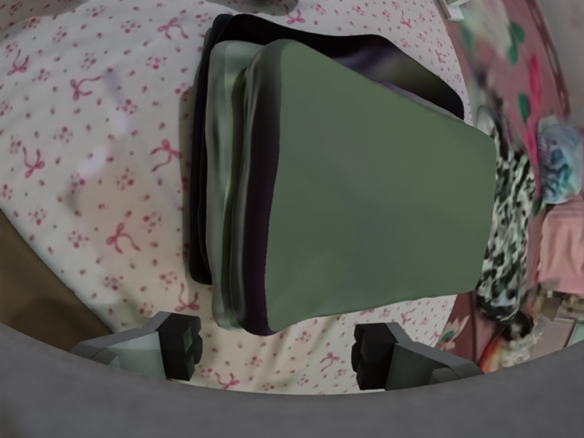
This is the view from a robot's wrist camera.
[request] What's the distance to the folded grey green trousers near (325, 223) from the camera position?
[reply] 0.16 meters
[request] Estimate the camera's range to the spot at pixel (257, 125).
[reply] 0.15 meters
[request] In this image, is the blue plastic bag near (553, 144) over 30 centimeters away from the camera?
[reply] yep
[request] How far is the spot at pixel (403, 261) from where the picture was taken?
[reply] 0.19 meters
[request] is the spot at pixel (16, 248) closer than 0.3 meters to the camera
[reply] yep
